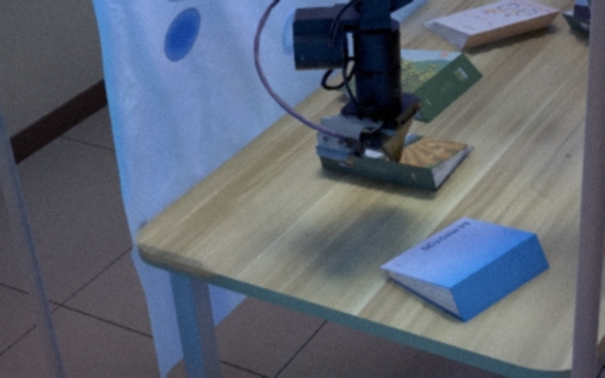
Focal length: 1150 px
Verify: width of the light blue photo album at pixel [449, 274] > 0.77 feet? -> No.
